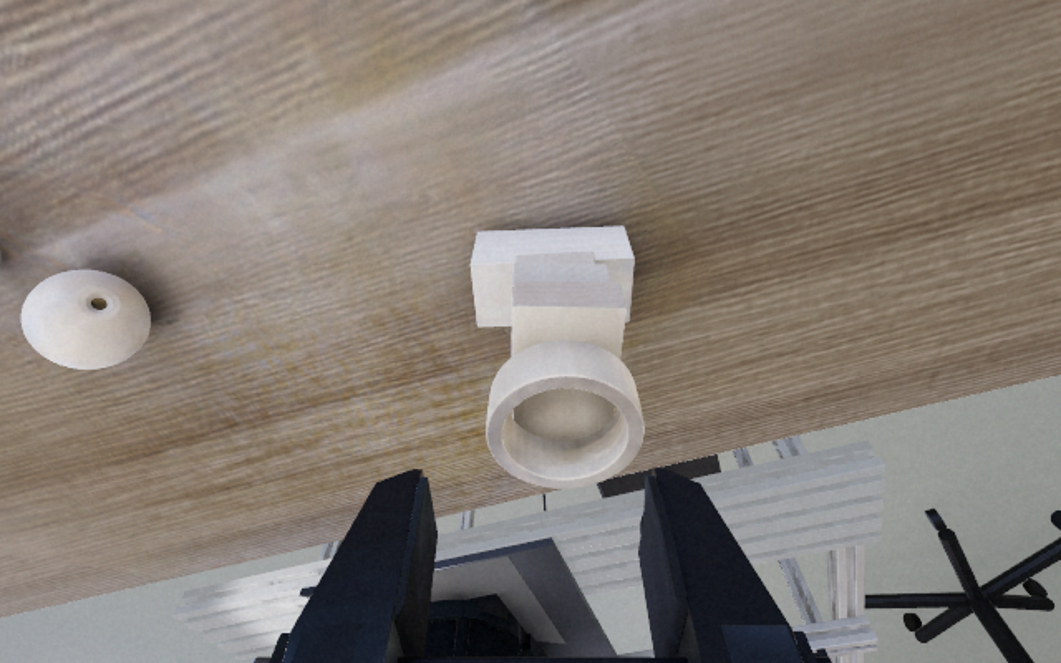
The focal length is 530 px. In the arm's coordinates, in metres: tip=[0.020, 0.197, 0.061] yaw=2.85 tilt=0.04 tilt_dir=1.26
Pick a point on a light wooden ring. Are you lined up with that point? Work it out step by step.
Light wooden ring: at (582, 464)
Spot straight below the gripper: (538, 404)
Offset right in the image: about 0.013 m
Offset up in the image: about -0.013 m
Image right, in the arm's axes = (cos(yaw), sin(yaw)) = (cos(2.85), sin(2.85)) = (-0.958, 0.287)
Image up, in the arm's axes = (-sin(yaw), cos(yaw)) = (-0.287, -0.958)
Move = offset right * image right + offset up * image up = 0.013 * (-0.958, 0.287) + (-0.013) * (-0.287, -0.958) = (-0.009, 0.016) m
Target = tip + move = (0.020, 0.197) + (-0.009, 0.016) = (0.011, 0.213) m
Distance to move = sqrt((-0.009)^2 + 0.016^2) = 0.018 m
Lined up (within 0.02 m)? 0.018 < 0.02, so yes
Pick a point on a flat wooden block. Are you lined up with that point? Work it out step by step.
Flat wooden block: at (584, 322)
Spot straight below the gripper: (538, 404)
Offset right in the image: about 0.012 m
Offset up in the image: about 0.029 m
Image right, in the arm's axes = (cos(yaw), sin(yaw)) = (cos(2.85), sin(2.85)) = (-0.958, 0.287)
Image up, in the arm's axes = (-sin(yaw), cos(yaw)) = (-0.287, -0.958)
Move = offset right * image right + offset up * image up = 0.012 * (-0.958, 0.287) + 0.029 * (-0.287, -0.958) = (-0.020, -0.024) m
Target = tip + move = (0.020, 0.197) + (-0.020, -0.024) = (0.000, 0.173) m
Distance to move = sqrt((-0.020)^2 + (-0.024)^2) = 0.031 m
Lined up (within 0.02 m)? 0.031 >= 0.02, so no
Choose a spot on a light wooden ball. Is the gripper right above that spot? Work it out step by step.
Light wooden ball: at (75, 304)
Spot straight below the gripper: (538, 404)
Offset right in the image: about -0.179 m
Offset up in the image: about -0.003 m
Image right, in the arm's axes = (cos(yaw), sin(yaw)) = (cos(2.85), sin(2.85)) = (-0.958, 0.287)
Image up, in the arm's axes = (-sin(yaw), cos(yaw)) = (-0.287, -0.958)
Move = offset right * image right + offset up * image up = -0.179 * (-0.958, 0.287) + (-0.003) * (-0.287, -0.958) = (0.172, -0.048) m
Target = tip + move = (0.020, 0.197) + (0.172, -0.048) = (0.192, 0.149) m
Distance to move = sqrt(0.172^2 + (-0.048)^2) = 0.179 m
Lined up (within 0.02 m)? 0.179 >= 0.02, so no
